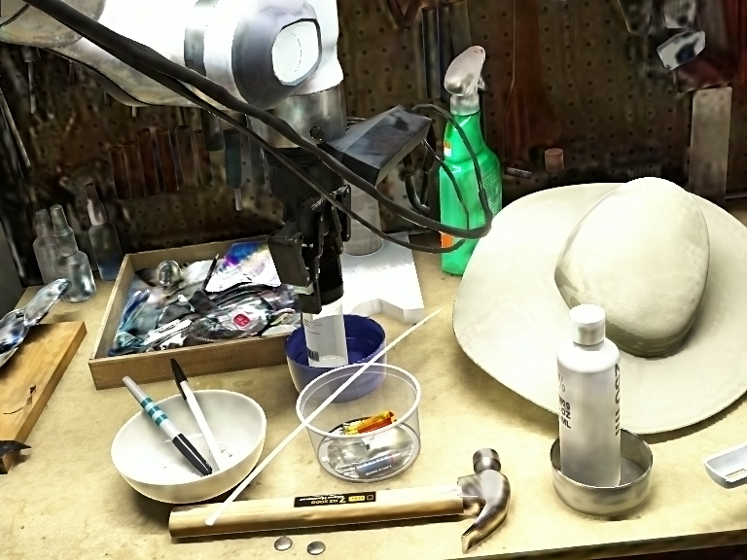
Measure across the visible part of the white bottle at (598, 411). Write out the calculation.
Real size ≈ 5.0 cm
Edges: (559, 413), (620, 411)
Apparent size = √((620 − 559)² + (413 − 411)²) = 61 px
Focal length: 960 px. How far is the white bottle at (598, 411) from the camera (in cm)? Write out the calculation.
Depth = focal length × real size ÷ apparent size = 960 × 5.0 ÷ 61 = 78.7 cm
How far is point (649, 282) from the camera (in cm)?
94.0
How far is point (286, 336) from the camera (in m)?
1.055
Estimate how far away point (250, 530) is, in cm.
83.2
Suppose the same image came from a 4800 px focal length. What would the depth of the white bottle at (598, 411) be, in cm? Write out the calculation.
Depth = focal length × real size ÷ apparent size = 4800 × 5.0 ÷ 61 = 393.4 cm
